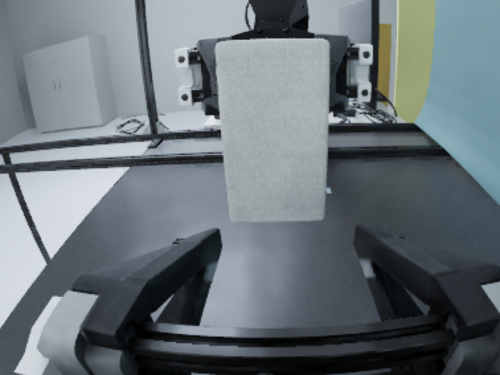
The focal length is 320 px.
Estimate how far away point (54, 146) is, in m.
0.81
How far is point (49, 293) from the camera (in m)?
0.31
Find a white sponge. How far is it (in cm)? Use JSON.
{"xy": [271, 176], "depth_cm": 17.8}
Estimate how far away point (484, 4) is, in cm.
46.3
